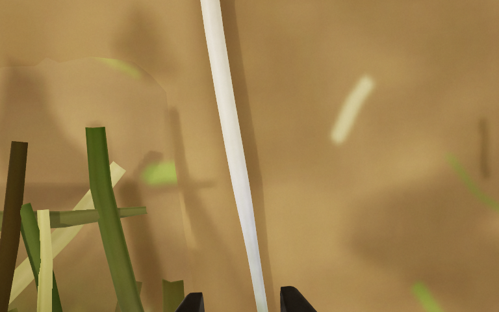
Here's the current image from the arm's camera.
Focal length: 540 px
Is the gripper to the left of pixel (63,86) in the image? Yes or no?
No
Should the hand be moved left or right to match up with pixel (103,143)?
Left
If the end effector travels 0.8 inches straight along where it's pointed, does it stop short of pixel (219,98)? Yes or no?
Yes
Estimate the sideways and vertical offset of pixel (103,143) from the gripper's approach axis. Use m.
0.032 metres left, then 0.026 metres up
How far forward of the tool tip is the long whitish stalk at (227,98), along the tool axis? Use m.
0.040 metres
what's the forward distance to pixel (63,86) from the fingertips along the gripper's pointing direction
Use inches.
1.9 inches
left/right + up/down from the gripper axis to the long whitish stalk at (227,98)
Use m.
0.002 metres left, then 0.034 metres up
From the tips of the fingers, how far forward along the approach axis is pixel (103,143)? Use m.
0.030 metres
